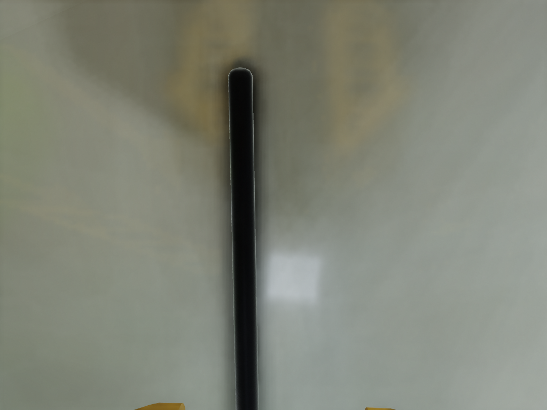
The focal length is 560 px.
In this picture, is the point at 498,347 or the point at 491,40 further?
the point at 498,347

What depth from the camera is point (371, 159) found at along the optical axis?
11.2cm

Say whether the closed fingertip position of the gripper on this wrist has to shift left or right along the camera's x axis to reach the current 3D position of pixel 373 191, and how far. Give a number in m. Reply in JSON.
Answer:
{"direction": "right", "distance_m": 0.021}

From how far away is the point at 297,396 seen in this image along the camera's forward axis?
0.152m

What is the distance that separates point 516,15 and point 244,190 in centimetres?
5.8

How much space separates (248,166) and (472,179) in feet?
0.151

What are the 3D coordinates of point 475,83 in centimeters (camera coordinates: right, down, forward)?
(3.7, -2.3, 10.3)

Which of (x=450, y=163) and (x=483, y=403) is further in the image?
(x=483, y=403)

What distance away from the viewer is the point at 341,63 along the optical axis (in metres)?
0.102

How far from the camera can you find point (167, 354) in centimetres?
14.5

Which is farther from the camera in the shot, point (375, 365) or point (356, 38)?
point (375, 365)

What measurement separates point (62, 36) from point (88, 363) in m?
0.087

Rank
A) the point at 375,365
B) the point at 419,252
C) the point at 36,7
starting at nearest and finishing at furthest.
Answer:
the point at 36,7 < the point at 419,252 < the point at 375,365

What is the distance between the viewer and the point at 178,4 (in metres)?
0.097

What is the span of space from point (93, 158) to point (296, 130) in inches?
1.66

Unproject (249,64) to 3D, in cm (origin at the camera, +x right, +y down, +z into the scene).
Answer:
(-0.4, -2.6, 10.3)

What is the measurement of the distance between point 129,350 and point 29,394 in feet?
0.119

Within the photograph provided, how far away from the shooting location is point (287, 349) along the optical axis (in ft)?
0.468

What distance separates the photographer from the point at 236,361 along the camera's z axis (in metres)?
0.138

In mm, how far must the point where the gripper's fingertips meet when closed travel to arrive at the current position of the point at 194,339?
54

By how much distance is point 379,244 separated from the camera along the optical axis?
12.4cm

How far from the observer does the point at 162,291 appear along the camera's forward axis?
13.3cm

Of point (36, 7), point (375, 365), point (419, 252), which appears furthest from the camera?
point (375, 365)

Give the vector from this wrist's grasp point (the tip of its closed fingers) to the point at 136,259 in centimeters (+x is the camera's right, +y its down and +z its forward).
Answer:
(-3.2, -2.4, 3.7)

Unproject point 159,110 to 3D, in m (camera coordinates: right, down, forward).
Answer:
(-0.022, -0.018, 0.108)

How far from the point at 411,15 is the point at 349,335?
3.09 inches
